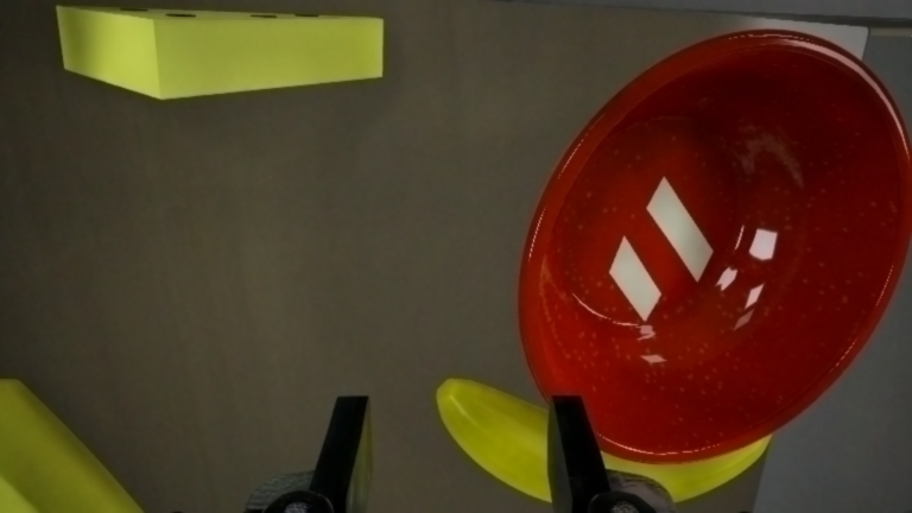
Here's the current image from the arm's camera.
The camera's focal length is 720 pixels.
The red bowl at pixel [762, 225] is on the left or the right of the end effector? Use a full sentence.
Horizontally, the red bowl at pixel [762, 225] is offset from the gripper to the right.
Side offset from my fingertips to the yellow block at pixel [159, 67], in cm? Use a full sentence.
The lateral shift required before the jaws line up with the yellow block at pixel [159, 67] is 6.9 centimetres to the left.
How do I reposition the tool tip sideways and up or down so it's aimed at the surface at [803, 100], in cm? Use a full sentence.
In its own frame, the gripper should go toward the surface at [803, 100] by 12.6 centimetres to the right and 6.2 centimetres up.
Compute the distance along the gripper's forward axis from the finger tips to the yellow block at pixel [159, 67]. Give it in cm. Use a full sentence.
The yellow block at pixel [159, 67] lies ahead of the gripper tips, along the gripper axis, by 2.5 centimetres.
Are the gripper fingertips closer than 34 centimetres to the surface at [590, 274]?
Yep.
How much should the hand move in the plane normal to the approach direction to point right at the surface at [726, 197], in cm? Use a full sentence.
In the plane normal to the approach direction, the tool must move to align with the surface at [726, 197] by 11.3 centimetres to the right and 1.8 centimetres up.
Project the fingertip-to-red bowl at pixel [762, 225] vector onto the approach axis: how long is it, in cm? Use a full sentence.
The forward offset of the red bowl at pixel [762, 225] from the gripper's fingertips along the tool axis is 14.6 centimetres.
